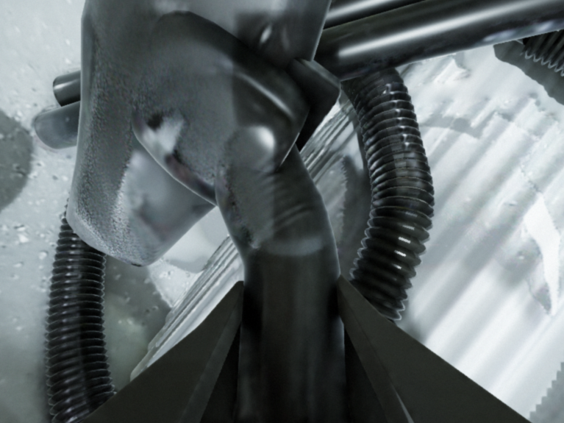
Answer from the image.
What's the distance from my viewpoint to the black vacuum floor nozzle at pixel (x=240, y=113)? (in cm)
10.0 centimeters.
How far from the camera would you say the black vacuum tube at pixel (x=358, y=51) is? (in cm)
18.4 centimeters.
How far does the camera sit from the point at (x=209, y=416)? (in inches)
3.5 inches.
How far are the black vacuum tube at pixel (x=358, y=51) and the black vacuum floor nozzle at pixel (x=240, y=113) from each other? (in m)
0.122 meters.
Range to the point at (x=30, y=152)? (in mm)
276 millimeters.
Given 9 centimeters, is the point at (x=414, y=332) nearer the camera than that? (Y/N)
N.
